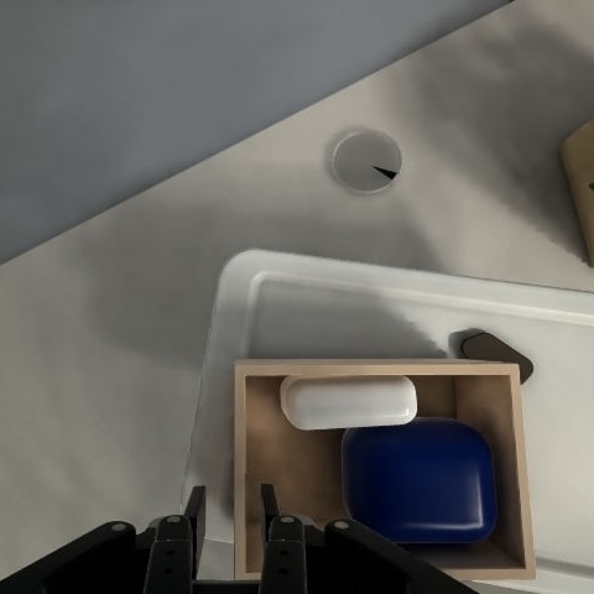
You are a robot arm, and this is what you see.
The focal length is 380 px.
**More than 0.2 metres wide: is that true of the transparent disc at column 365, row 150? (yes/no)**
no

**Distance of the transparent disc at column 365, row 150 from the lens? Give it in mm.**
about 427 millimetres

